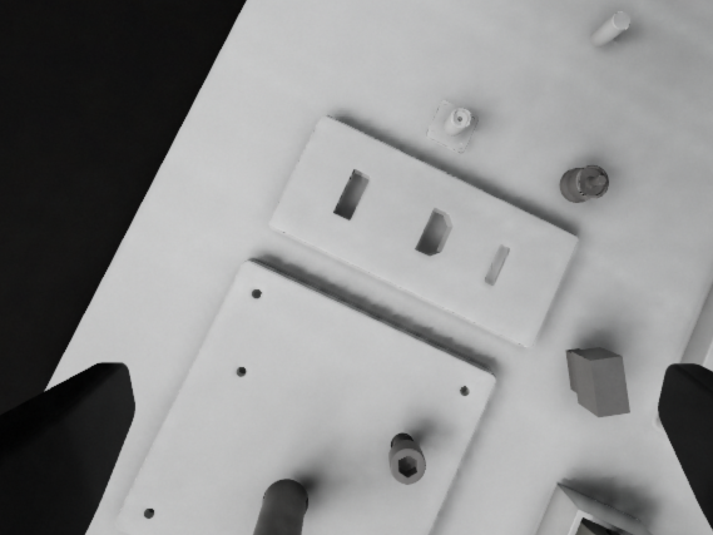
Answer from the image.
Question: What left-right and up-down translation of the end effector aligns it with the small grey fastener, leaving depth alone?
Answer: Right by 1.0 cm and down by 9.2 cm.

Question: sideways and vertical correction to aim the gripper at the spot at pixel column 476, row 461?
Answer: Right by 3.8 cm and down by 11.0 cm.

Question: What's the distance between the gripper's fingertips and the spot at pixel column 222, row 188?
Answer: About 14.5 cm.

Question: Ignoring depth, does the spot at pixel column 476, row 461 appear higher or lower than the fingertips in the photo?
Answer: Lower.

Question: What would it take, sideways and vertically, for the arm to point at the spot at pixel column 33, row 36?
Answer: Left by 14.7 cm and up by 5.5 cm.

